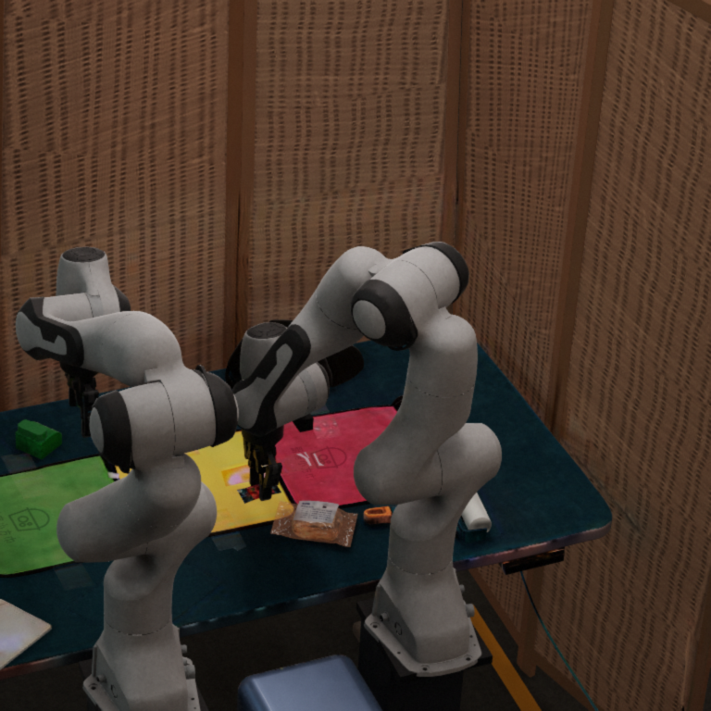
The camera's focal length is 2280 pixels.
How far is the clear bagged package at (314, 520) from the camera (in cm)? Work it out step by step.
Real size ≈ 14.5 cm
Edges: (275, 514), (354, 527)
Apparent size = √((354 - 275)² + (527 - 514)²) = 80 px
Depth = focal length · real size / apparent size = 2280 · 14.5 / 80 = 413.2 cm
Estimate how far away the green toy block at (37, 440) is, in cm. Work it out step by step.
Real size ≈ 8.2 cm
Edges: (16, 431), (56, 448)
Apparent size = √((56 - 16)² + (448 - 431)²) = 43 px
Depth = focal length · real size / apparent size = 2280 · 8.2 / 43 = 434.8 cm
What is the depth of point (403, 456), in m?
3.689
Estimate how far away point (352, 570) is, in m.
4.075
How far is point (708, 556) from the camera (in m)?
4.326
